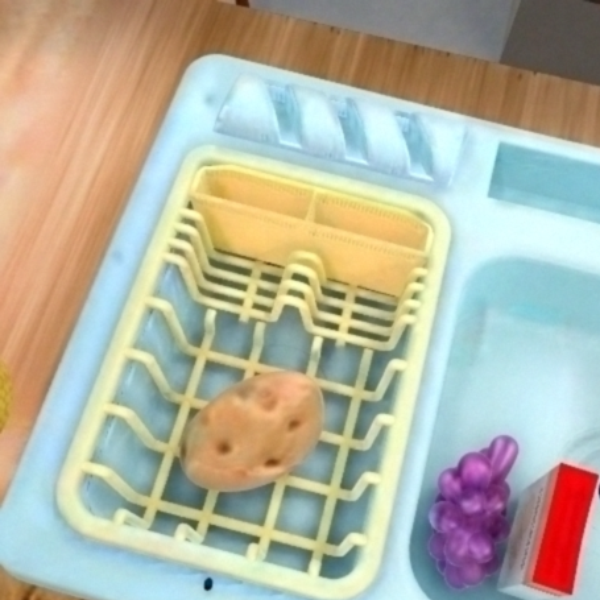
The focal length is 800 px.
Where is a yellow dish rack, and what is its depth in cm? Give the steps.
Pixel: (235, 205)
Opposite edges: (206, 570), (312, 168)
Span in the image = sqrt((312 - 206)^2 + (570 - 168)^2) = 416 px
True span: about 18.2 cm
Distance from the camera = focal length * true span / span in the image = 800 * 18.2 / 416 = 35.0 cm
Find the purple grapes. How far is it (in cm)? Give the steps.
Pixel: (464, 521)
Opposite edges: (462, 589), (476, 452)
Span in the image = sqrt((476 - 462)^2 + (589 - 452)^2) = 138 px
True span: about 5.9 cm
Distance from the camera = focal length * true span / span in the image = 800 * 5.9 / 138 = 34.2 cm
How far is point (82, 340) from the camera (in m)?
0.34
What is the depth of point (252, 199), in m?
0.38
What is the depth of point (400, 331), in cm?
35.6
